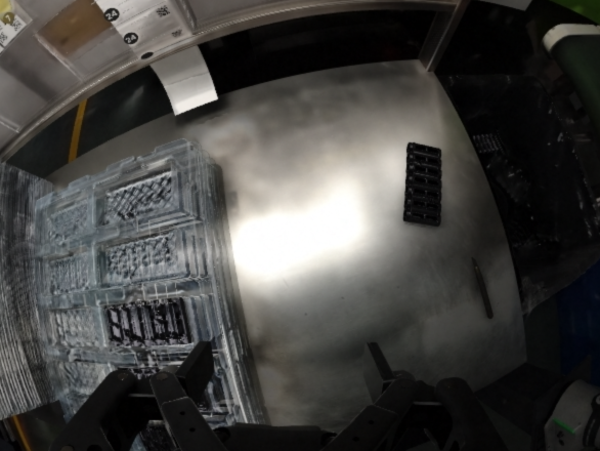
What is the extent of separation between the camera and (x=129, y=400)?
0.08 m

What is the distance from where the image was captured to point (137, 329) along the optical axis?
31.1 cm

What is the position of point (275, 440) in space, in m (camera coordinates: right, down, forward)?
(-0.008, 0.069, 0.066)

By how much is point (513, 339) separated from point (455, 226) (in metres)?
0.27

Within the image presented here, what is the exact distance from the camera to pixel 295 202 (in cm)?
45.5

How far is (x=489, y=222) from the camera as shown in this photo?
0.42m

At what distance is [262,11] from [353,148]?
0.28 metres

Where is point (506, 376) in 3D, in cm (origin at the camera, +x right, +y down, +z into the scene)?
(63.3, 46.9, 55.7)

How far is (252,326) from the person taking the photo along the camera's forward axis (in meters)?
0.42

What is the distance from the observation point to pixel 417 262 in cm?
42.2

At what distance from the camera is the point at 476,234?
0.42 m

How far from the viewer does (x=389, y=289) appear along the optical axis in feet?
1.37

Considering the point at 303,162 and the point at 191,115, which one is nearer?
the point at 303,162

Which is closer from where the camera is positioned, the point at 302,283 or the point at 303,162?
the point at 302,283

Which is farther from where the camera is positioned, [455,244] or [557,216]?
[557,216]

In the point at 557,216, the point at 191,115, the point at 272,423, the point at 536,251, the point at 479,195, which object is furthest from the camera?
the point at 536,251

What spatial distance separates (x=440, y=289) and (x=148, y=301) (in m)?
0.46

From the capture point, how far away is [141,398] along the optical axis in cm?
8.2

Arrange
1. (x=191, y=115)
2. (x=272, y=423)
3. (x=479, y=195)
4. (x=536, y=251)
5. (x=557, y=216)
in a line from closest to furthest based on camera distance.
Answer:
(x=272, y=423), (x=479, y=195), (x=191, y=115), (x=557, y=216), (x=536, y=251)

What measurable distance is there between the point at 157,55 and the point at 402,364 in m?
0.64

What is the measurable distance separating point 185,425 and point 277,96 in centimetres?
54.3

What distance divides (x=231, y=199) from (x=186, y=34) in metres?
0.29

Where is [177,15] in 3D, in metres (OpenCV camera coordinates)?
(-0.168, -0.284, 0.259)
